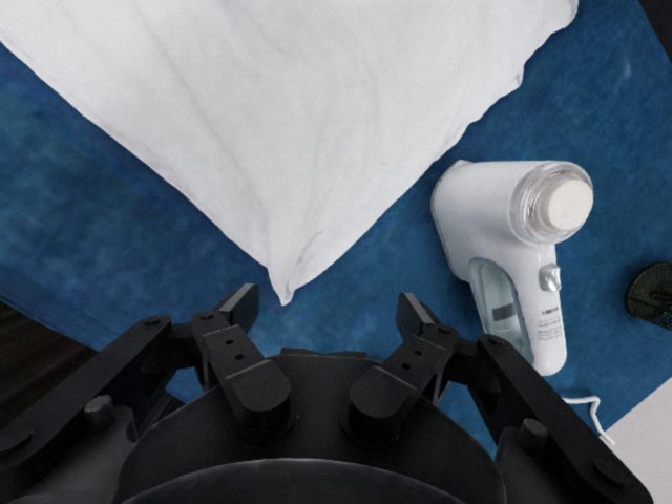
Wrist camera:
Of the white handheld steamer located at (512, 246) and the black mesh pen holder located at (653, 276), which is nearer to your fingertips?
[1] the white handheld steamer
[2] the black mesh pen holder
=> 1
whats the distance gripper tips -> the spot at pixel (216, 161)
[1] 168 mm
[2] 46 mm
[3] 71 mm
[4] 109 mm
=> 1
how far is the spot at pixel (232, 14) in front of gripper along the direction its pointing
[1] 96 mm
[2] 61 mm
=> 1
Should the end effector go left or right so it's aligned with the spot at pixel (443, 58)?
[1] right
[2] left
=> 1
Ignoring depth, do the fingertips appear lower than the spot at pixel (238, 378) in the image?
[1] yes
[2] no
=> 2
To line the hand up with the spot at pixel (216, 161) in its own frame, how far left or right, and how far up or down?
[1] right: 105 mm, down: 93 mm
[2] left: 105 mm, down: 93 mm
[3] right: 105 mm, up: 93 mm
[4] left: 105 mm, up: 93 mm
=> 4
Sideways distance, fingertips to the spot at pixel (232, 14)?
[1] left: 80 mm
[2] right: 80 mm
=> 1
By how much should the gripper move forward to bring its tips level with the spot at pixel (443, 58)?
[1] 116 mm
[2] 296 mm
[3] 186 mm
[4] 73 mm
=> 1
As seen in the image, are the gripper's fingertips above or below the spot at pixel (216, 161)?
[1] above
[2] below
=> 2
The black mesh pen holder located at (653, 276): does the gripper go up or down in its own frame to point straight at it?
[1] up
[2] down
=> 2
